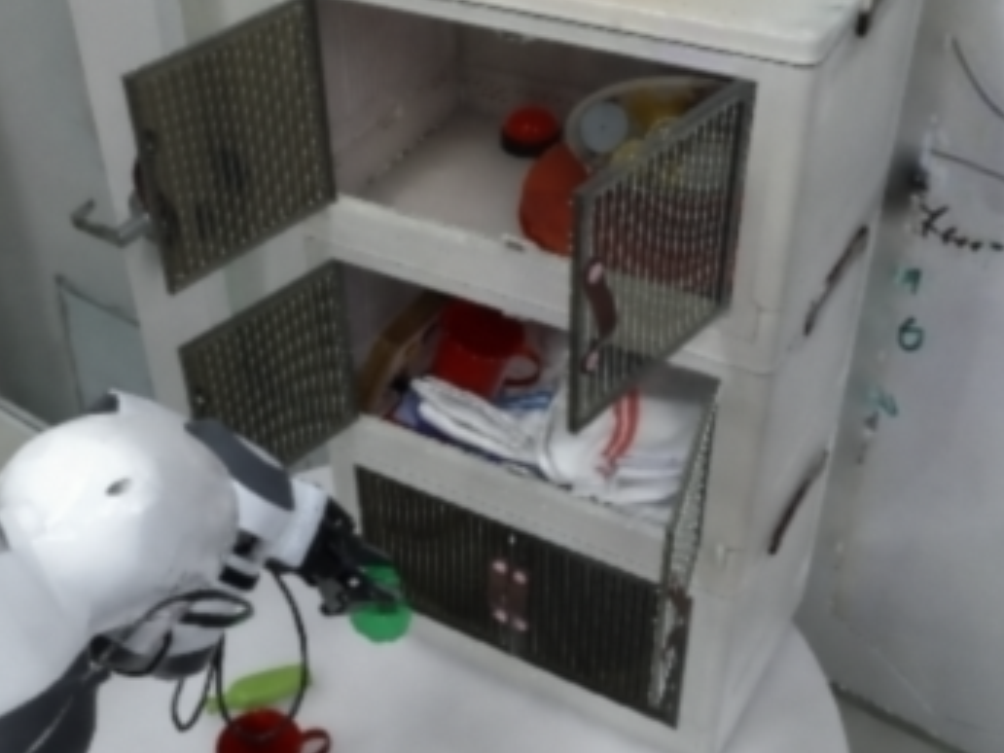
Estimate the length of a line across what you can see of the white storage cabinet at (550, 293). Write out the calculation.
Physical size ≈ 67.2 cm
Opposite edges: (146, 212), (852, 354)
Size in pixels = √((852 - 146)² + (354 - 212)²) = 720 px
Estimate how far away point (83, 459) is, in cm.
60.2
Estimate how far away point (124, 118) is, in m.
1.784
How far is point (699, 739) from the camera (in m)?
1.378
